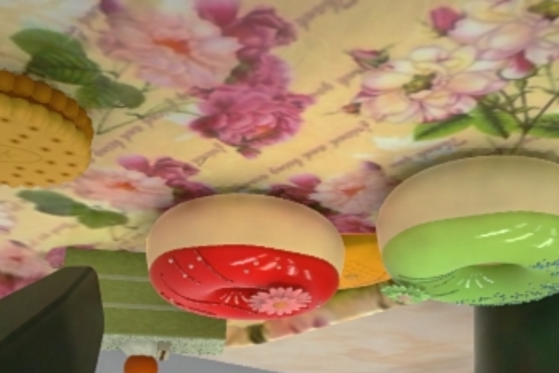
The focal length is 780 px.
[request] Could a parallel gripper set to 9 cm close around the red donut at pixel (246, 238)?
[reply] Yes.
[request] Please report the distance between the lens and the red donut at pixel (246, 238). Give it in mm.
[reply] 242 mm.
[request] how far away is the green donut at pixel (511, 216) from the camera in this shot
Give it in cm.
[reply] 21.4 cm.
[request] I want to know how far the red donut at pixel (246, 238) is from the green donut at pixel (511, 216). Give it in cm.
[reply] 8.0 cm.
